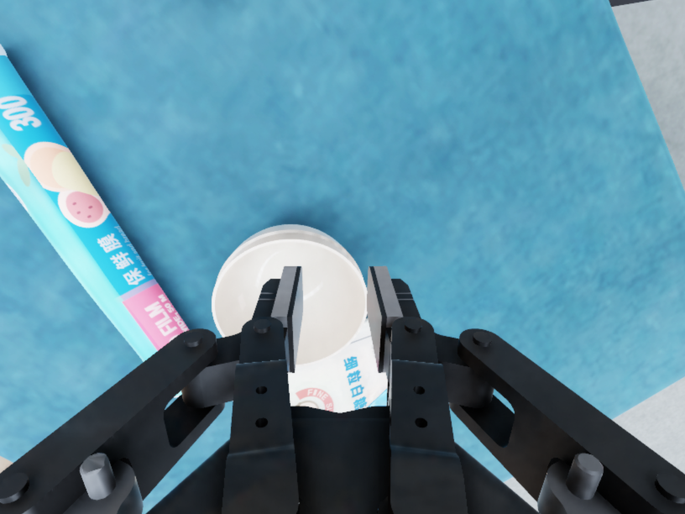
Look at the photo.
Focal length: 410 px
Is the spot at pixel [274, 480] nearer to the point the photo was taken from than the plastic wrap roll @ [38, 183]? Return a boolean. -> True
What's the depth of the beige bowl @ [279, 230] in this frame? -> 30.2 cm
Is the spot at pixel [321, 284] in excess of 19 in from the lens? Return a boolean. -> False
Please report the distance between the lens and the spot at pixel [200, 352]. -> 10.9 cm
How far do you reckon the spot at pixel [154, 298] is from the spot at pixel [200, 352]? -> 26.3 cm
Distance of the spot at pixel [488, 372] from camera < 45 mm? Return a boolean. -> False
